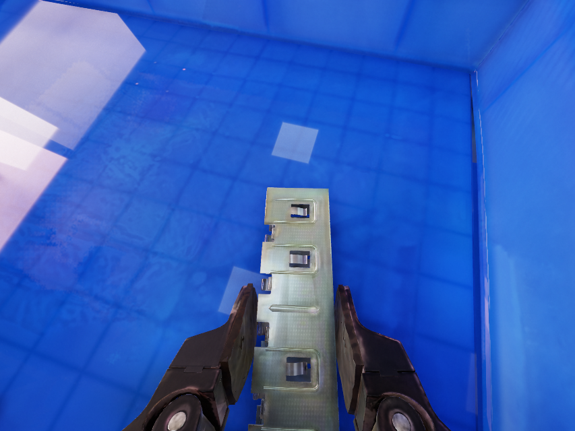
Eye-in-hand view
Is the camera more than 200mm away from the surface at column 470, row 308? no
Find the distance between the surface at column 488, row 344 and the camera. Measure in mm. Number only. 95
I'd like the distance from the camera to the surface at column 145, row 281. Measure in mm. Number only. 123
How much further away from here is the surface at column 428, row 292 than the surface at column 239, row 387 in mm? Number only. 40
